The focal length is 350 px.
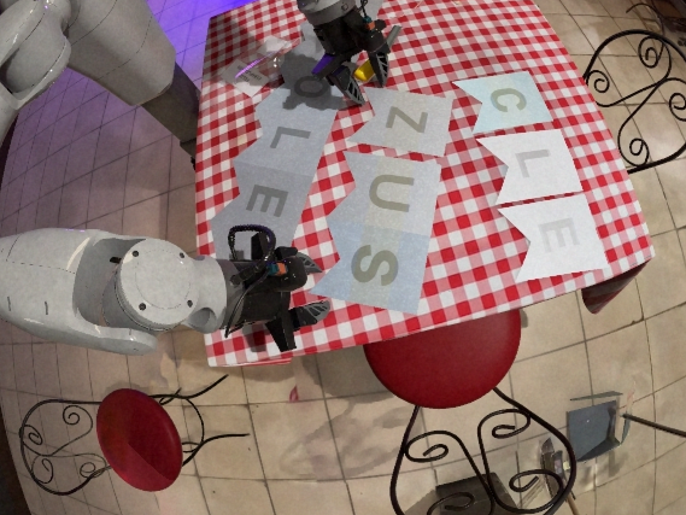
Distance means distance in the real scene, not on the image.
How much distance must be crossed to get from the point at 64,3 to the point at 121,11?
13.0 cm

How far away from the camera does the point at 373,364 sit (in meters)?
0.742

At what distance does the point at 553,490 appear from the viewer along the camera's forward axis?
0.994 metres

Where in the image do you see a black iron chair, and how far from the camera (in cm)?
[445,366], 70.0 cm

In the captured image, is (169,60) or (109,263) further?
(169,60)

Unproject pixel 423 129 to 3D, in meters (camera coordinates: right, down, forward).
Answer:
(0.129, -0.205, 0.526)

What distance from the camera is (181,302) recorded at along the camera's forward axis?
0.888ft

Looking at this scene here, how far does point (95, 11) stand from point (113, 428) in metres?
1.079

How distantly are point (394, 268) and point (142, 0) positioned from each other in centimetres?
69.7

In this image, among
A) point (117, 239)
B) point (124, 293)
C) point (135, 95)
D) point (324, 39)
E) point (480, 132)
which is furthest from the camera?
point (135, 95)

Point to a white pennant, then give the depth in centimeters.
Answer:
(538, 151), 48.4 centimeters

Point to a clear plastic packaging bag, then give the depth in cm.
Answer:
(253, 75), 59.0 cm

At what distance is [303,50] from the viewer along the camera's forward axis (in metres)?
0.597

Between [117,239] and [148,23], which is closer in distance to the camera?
[117,239]

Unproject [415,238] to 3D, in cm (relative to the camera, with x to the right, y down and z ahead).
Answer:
(10.4, -2.8, 49.6)

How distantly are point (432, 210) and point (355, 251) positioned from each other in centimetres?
12.9

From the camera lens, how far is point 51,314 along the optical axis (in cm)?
22.2

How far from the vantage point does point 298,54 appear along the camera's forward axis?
0.596 m

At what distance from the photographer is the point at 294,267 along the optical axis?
352 mm

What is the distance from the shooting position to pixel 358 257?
0.506m
